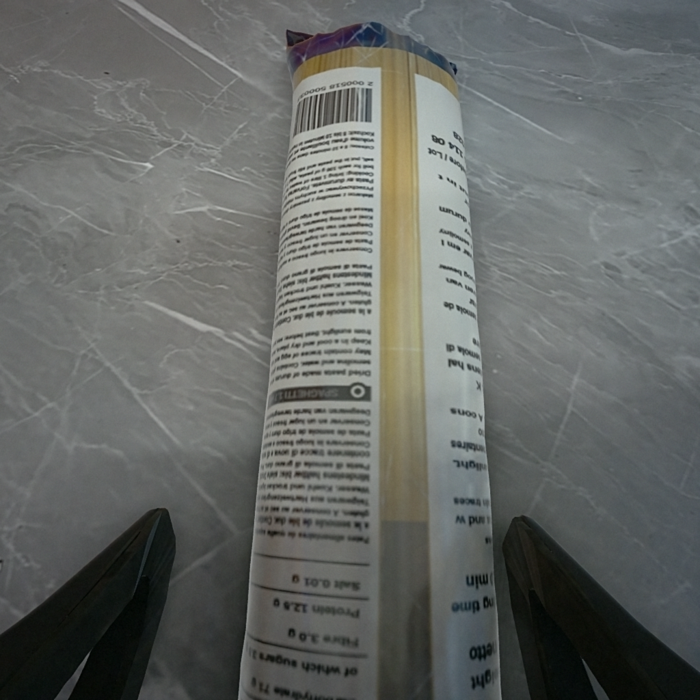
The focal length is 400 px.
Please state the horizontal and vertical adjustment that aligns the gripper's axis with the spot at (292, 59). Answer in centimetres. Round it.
2 cm left, 11 cm up.
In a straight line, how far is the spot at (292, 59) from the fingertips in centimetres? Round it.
Around 17 cm.
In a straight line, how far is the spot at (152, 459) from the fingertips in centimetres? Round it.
Around 7 cm.
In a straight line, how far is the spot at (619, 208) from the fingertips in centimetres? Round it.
Around 17 cm.
